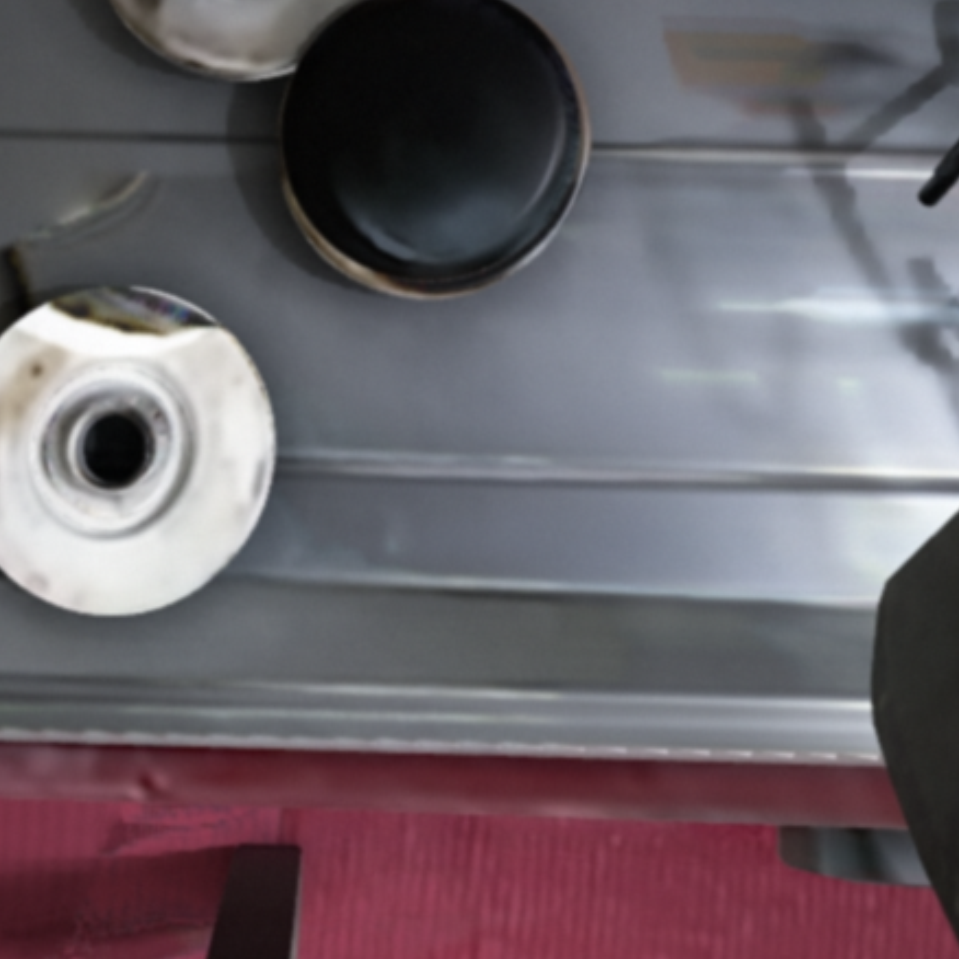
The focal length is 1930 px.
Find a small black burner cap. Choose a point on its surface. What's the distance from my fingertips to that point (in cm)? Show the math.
Where the fingertips would meet: pixel (213, 542), depth ~ 12.7 cm
Small black burner cap: pixel (452, 130), depth ~ 41.2 cm
Forward = object depth - fingertip depth = 41.2 - 12.7 = 28.5 cm
Right of the fingertips ~ 3.4 cm
Down from the fingertips ~ -3.7 cm
Distance = sqrt(forward**2 + right**2 + down**2) = sqrt(28.5**2 + 3.4**2 + (-3.7)**2) = 28.9 cm
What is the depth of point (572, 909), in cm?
121.4
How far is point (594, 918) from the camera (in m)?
1.21
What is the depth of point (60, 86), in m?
0.44
